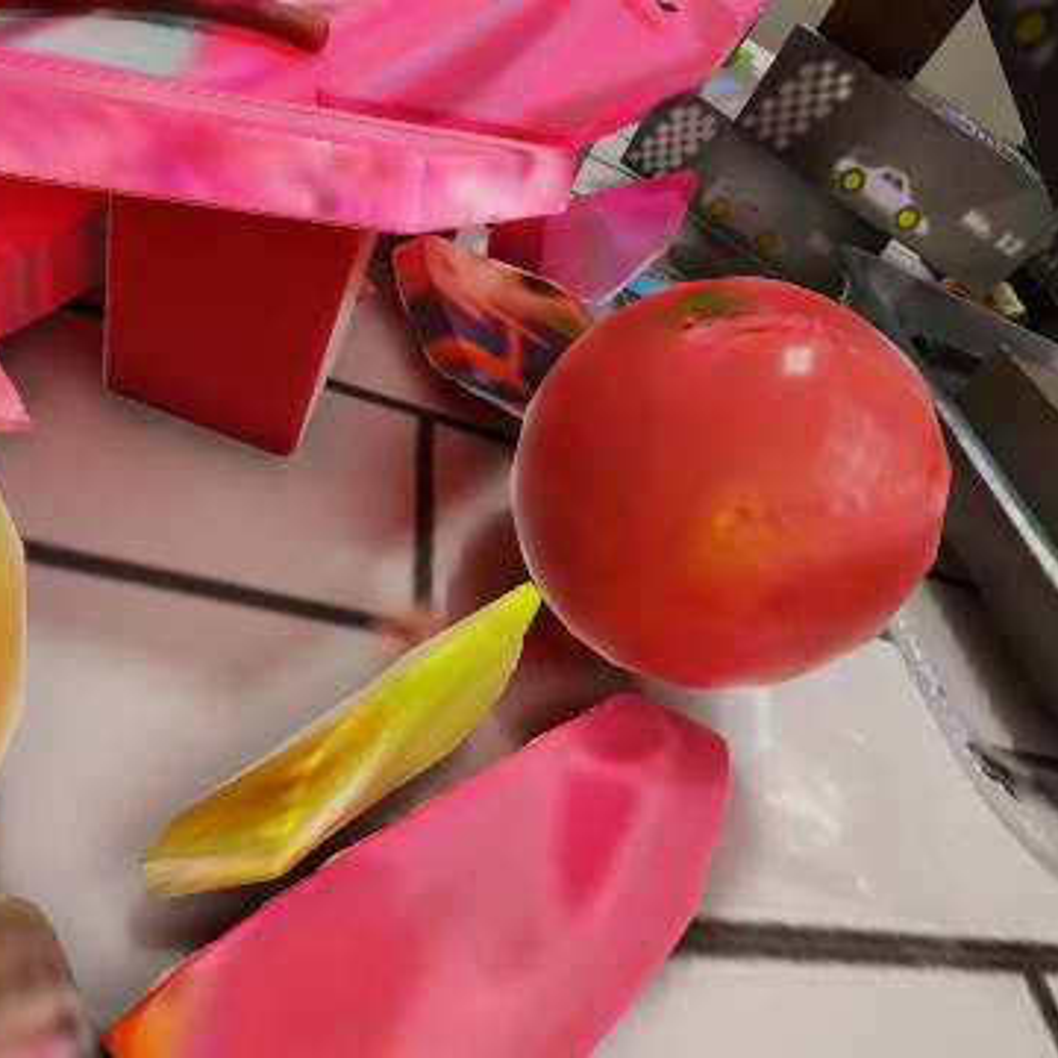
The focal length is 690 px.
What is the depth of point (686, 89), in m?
0.104
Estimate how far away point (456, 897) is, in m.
0.084
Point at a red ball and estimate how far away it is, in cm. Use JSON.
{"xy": [812, 433], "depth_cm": 8.3}
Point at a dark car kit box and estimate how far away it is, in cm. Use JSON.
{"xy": [909, 168], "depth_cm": 26.9}
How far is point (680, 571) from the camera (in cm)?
8.8
